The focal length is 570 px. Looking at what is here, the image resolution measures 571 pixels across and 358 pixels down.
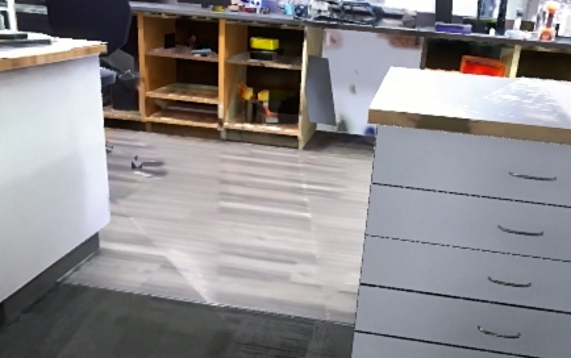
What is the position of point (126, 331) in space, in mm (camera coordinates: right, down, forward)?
(-536, 521, 1962)

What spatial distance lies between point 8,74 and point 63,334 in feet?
2.77

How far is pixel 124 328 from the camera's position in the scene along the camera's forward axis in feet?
6.48

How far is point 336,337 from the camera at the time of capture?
196.7 centimetres

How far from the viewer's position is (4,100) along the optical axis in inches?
72.41

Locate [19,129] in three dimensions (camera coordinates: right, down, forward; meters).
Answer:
(-0.844, -0.150, 1.915)

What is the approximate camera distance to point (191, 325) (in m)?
2.01

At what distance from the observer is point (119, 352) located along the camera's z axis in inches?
72.69

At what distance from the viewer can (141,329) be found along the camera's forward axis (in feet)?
6.47

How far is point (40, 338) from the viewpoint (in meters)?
1.90

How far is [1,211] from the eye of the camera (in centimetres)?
186.3

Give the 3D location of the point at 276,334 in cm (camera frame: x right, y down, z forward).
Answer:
(-2.9, 54.5, 197.0)

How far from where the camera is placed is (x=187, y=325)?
6.579 feet
